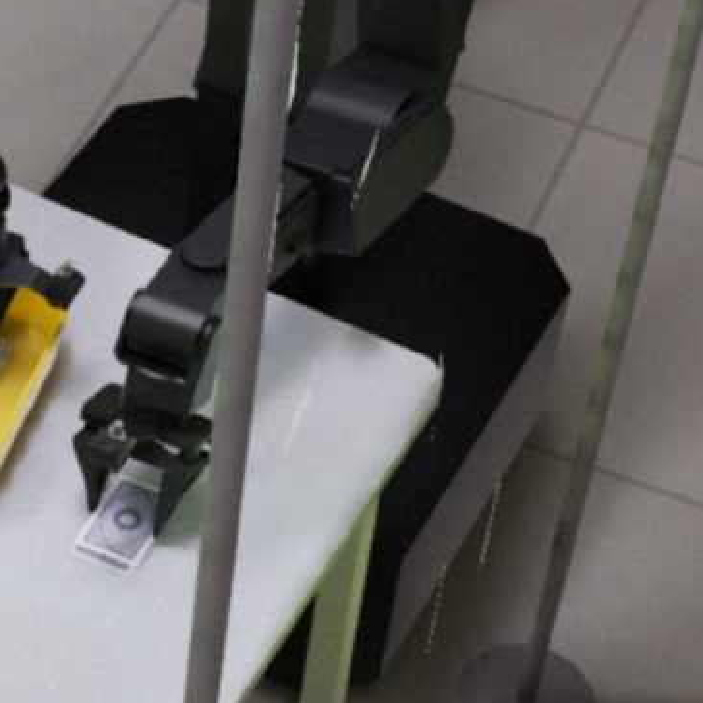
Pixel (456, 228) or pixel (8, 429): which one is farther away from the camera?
Pixel (456, 228)
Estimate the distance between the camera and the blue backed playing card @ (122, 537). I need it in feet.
7.7 ft
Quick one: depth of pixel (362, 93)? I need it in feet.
8.1 ft
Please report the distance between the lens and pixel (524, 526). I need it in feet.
11.2 ft
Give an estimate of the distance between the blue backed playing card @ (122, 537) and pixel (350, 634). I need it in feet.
1.5 ft
